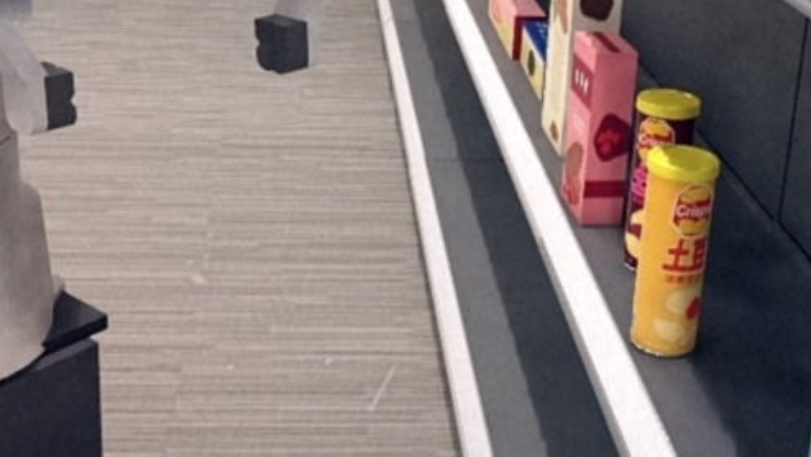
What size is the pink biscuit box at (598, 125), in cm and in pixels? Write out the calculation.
Actual size ≈ 25.0 cm
Opposite edges: (590, 223), (607, 31)
Size in the image = sqrt((607 - 590)^2 + (223 - 31)^2) = 193 px
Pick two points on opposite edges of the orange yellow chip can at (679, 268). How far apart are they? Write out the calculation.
Actual size ≈ 6.5 cm
Opposite edges: (638, 263), (704, 271)
Size in the image = sqrt((704 - 638)^2 + (271 - 263)^2) = 66 px
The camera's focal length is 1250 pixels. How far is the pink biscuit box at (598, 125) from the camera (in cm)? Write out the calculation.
Distance = focal length * actual size / size in the image = 1250 * 25.0 / 193 = 161.9 cm
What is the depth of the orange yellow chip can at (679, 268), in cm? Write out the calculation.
Distance = focal length * actual size / size in the image = 1250 * 6.5 / 66 = 123.1 cm
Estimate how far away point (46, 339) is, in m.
0.78
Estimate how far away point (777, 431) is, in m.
1.18
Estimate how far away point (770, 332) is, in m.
1.36
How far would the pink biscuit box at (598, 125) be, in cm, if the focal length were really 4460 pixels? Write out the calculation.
Distance = focal length * actual size / size in the image = 4460 * 25.0 / 193 = 577.7 cm
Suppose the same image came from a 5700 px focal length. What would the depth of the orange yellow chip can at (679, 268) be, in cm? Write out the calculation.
Distance = focal length * actual size / size in the image = 5700 * 6.5 / 66 = 561.4 cm
